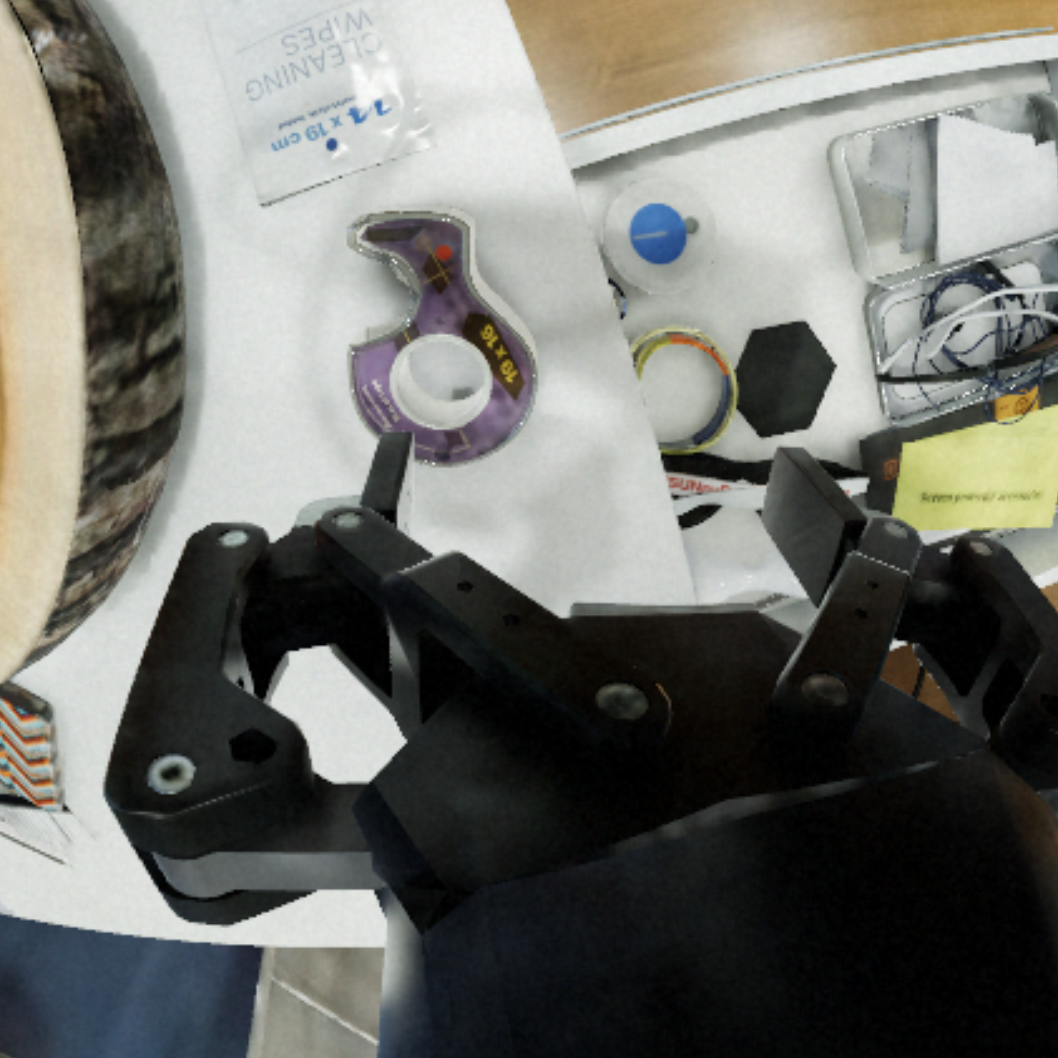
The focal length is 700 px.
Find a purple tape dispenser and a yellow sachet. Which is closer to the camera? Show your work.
Purple tape dispenser: at (441, 430), depth ≈ 20.4 cm
Yellow sachet: at (1029, 473), depth ≈ 34.2 cm
Depths: 20.4 < 34.2
Answer: purple tape dispenser
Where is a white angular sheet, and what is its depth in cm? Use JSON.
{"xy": [1011, 187], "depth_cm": 28.0}
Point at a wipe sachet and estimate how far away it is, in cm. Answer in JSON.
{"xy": [330, 16], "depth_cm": 17.2}
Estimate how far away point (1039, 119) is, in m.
0.270
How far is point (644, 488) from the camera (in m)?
0.234
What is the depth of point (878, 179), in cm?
30.0
